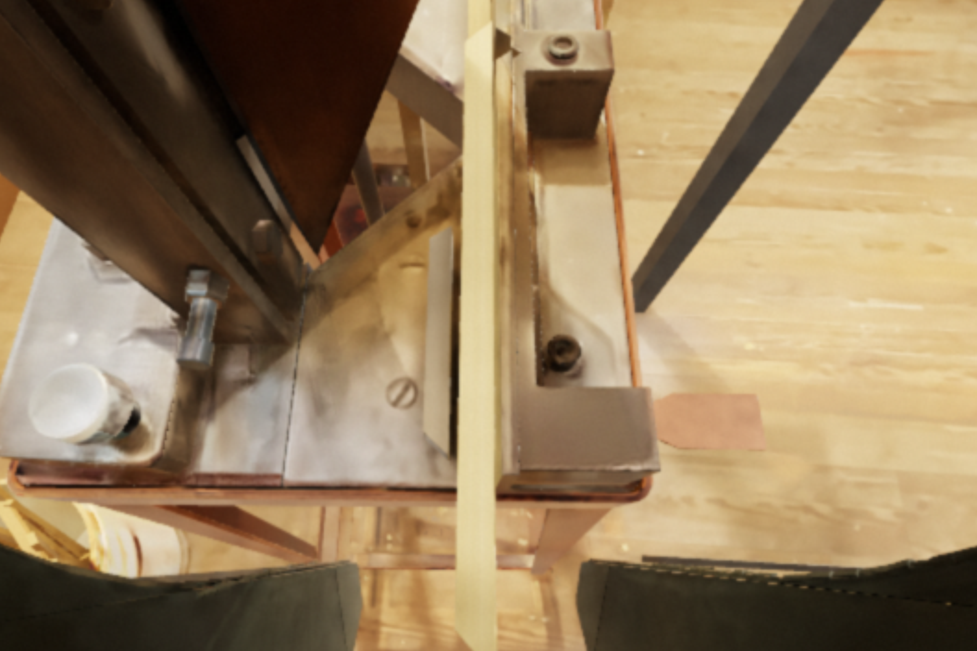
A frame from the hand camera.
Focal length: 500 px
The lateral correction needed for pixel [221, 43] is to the left.
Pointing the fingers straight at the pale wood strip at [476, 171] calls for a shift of 0.004 meters right and 0.068 meters up.
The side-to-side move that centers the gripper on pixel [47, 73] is 0.072 meters left.
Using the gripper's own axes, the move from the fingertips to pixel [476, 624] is 0.003 meters right, 0.038 meters down and 0.016 meters forward.
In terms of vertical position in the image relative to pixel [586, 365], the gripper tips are further down.
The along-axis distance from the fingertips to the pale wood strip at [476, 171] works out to 0.110 meters.
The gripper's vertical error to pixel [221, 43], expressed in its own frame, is 0.097 meters up.
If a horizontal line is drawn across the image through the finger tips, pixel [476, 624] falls below it.
